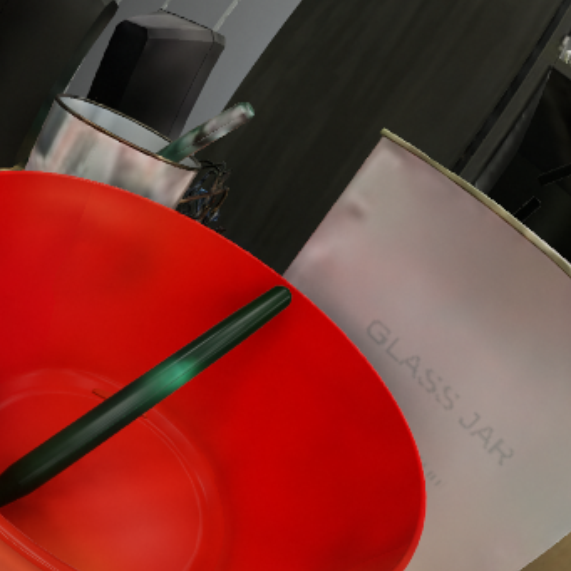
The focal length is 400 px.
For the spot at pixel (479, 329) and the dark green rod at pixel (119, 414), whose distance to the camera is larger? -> The spot at pixel (479, 329).
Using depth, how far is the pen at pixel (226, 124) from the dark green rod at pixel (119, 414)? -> 0.103 metres.
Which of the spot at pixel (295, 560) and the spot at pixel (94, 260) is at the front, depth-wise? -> The spot at pixel (295, 560).
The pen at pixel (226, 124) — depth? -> 0.134 metres.
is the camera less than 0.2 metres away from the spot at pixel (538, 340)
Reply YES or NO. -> YES.
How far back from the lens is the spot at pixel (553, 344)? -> 0.115 metres.
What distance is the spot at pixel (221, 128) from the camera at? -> 0.135 metres.
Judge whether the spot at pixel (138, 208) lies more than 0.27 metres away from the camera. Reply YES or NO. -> NO.
